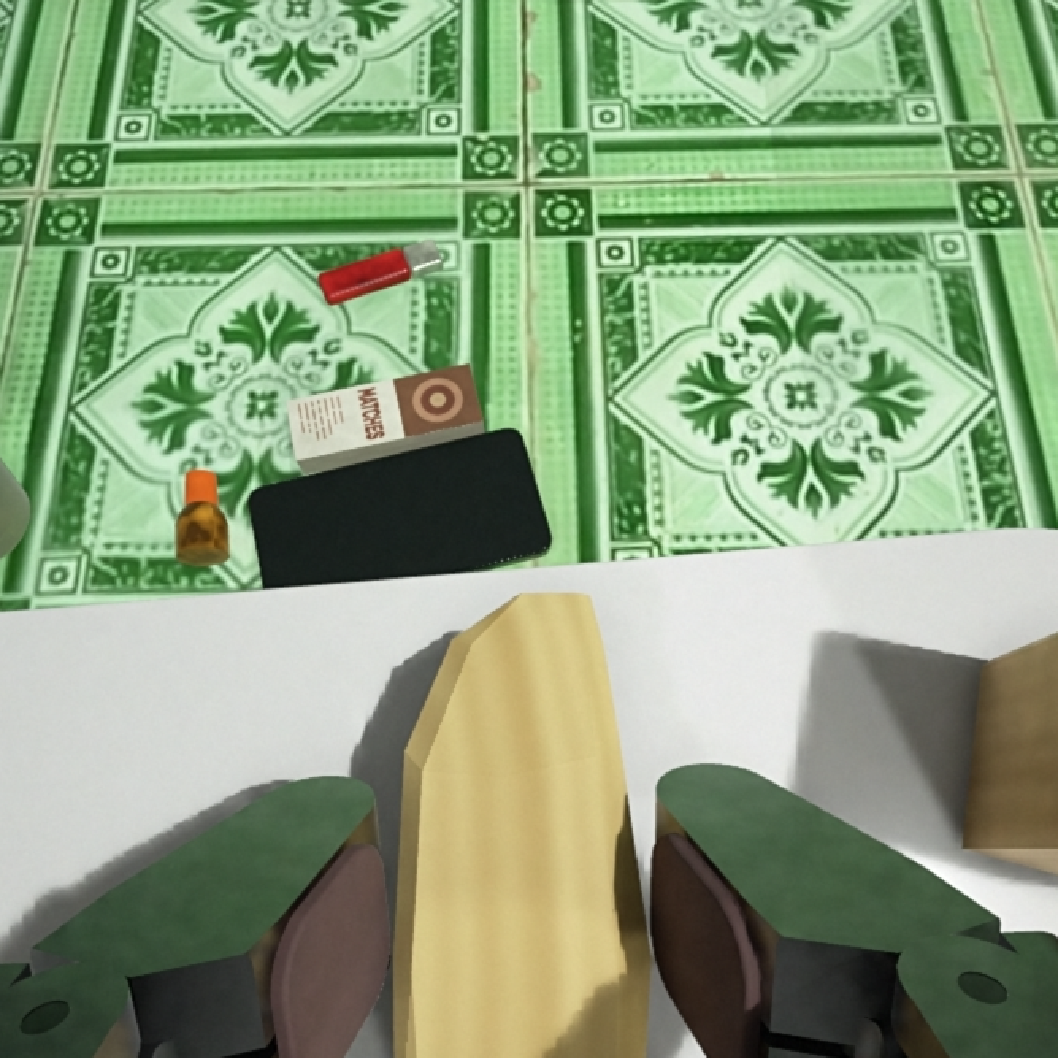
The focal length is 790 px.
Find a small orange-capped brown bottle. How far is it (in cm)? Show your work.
Position in the image: (207, 529)
Edge pixels: (202, 501), (202, 566)
Size in the image = 566 - 501 = 65 px
True size ≈ 4.7 cm
Depth = focal length × true size / size in the image = 790 × 4.7 / 65 = 57.1 cm
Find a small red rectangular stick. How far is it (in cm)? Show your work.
Position in the image: (373, 275)
Edge pixels: (322, 290), (439, 253)
Size in the image = √((439 - 322)² + (290 - 253)²) = 123 px
True size ≈ 10.1 cm
Depth = focal length × true size / size in the image = 790 × 10.1 / 123 = 64.9 cm
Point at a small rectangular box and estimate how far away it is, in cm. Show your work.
Position in the image: (392, 421)
Edge pixels: (291, 438), (478, 400)
Size in the image = √((478 - 291)² + (438 - 400)²) = 191 px
True size ≈ 14.4 cm
Depth = focal length × true size / size in the image = 790 × 14.4 / 191 = 59.6 cm
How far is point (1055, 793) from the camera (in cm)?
15.5
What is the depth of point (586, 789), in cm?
14.0
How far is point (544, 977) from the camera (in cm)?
13.1
